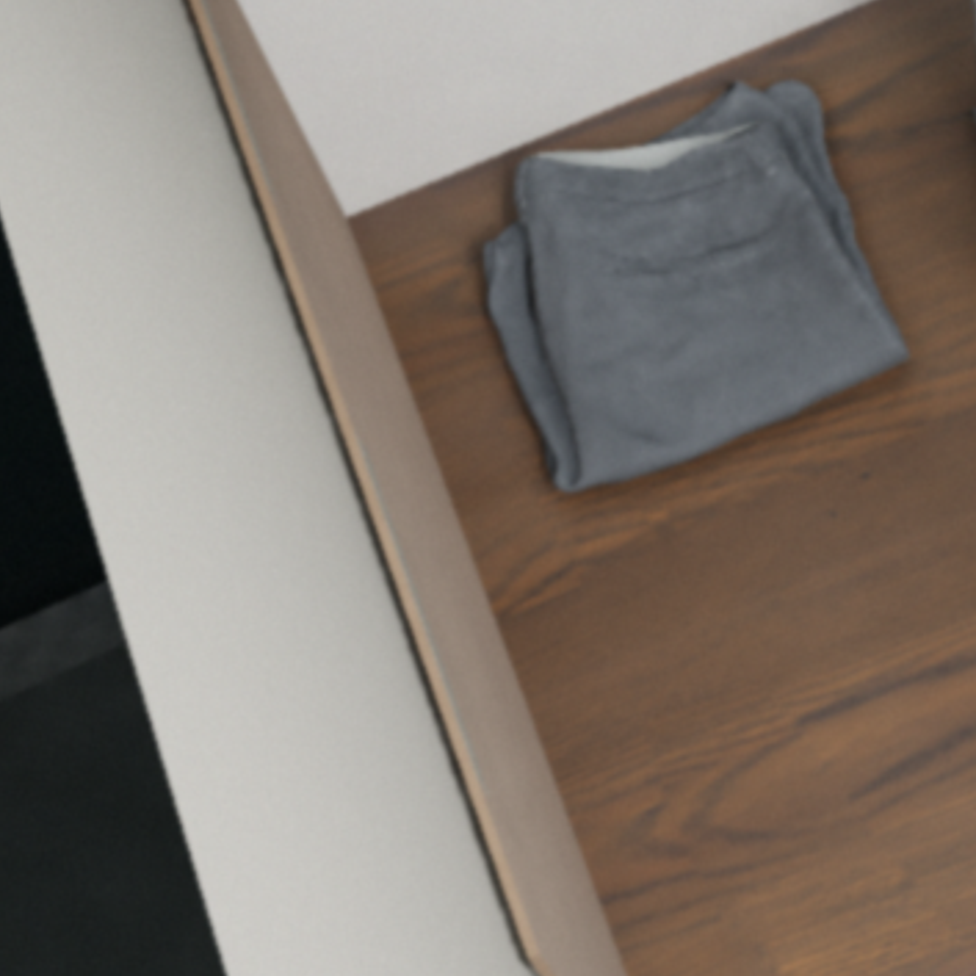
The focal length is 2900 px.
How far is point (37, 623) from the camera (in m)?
2.96
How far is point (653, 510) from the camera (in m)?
2.16
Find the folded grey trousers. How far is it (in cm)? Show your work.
Location: (739, 327)
Edge pixels: (503, 345), (851, 220)
Span in pixels = sqrt((851 - 503)^2 + (345 - 220)^2) = 370 px
Actual span ≈ 28.3 cm
Depth = focal length * actual span / span in pixels = 2900 * 28.3 / 370 = 221.8 cm
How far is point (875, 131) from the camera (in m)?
2.28
